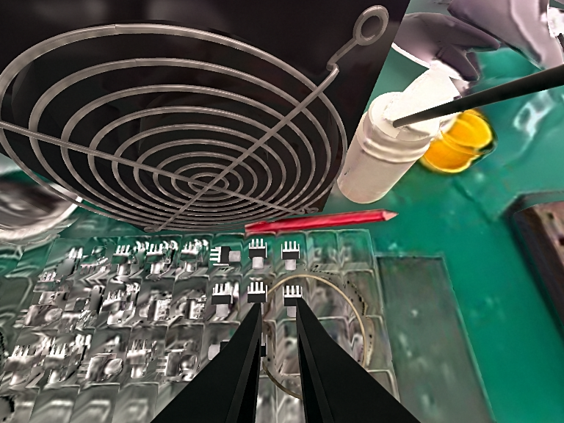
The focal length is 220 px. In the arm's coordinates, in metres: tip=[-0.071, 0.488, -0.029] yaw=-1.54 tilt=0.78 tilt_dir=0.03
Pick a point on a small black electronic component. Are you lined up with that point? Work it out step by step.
Small black electronic component: pixel (257, 255)
Where the gripper would land if it went straight down: (279, 310)
Gap right in the picture ≈ -0.011 m
Gap up in the picture ≈ 0.029 m
Picture right, in the arm's axes = (cos(yaw), sin(yaw)) = (cos(-1.54), sin(-1.54)) = (0.031, -1.000)
Picture up, in the arm's axes = (-sin(yaw), cos(yaw)) = (1.000, 0.031)
Move = gap right × picture right + gap up × picture up = -0.011 × (0.031, -1.000) + 0.029 × (1.000, 0.031) = (0.029, 0.012) m
Target = tip + move = (-0.071, 0.488) + (0.029, 0.012) = (-0.042, 0.500) m
Distance to move = √(0.029² + 0.012²) = 0.031 m
Lined up (within 0.02 m)? 0.031 ≥ 0.02, so no
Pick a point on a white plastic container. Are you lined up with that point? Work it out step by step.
White plastic container: pixel (393, 149)
Where the gripper would land if it went straight down: (279, 310)
Gap right in the picture ≈ 0.056 m
Gap up in the picture ≈ 0.068 m
Picture right, in the arm's axes = (cos(yaw), sin(yaw)) = (cos(-1.54), sin(-1.54)) = (0.031, -1.000)
Picture up, in the arm's axes = (-sin(yaw), cos(yaw)) = (1.000, 0.031)
Move = gap right × picture right + gap up × picture up = 0.056 × (0.031, -1.000) + 0.068 × (1.000, 0.031) = (0.070, -0.054) m
Target = tip + move = (-0.071, 0.488) + (0.070, -0.054) = (-0.001, 0.434) m
Distance to move = √(0.070² + (-0.054)²) = 0.088 m
Lined up (within 0.02 m)? 0.088 ≥ 0.02, so no
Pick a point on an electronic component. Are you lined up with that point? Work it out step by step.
Electronic component: pixel (45, 313)
Where the gripper would land if it went straight down: (279, 310)
Gap right in the picture ≈ -0.122 m
Gap up in the picture ≈ 0.002 m
Picture right, in the arm's axes = (cos(yaw), sin(yaw)) = (cos(-1.54), sin(-1.54)) = (0.031, -1.000)
Picture up, in the arm's axes = (-sin(yaw), cos(yaw)) = (1.000, 0.031)
Move = gap right × picture right + gap up × picture up = -0.122 × (0.031, -1.000) + 0.002 × (1.000, 0.031) = (-0.002, 0.122) m
Target = tip + move = (-0.071, 0.488) + (-0.002, 0.122) = (-0.073, 0.610) m
Distance to move = √((-0.002)² + 0.122²) = 0.122 m
Lined up (within 0.02 m)? 0.122 ≥ 0.02, so no
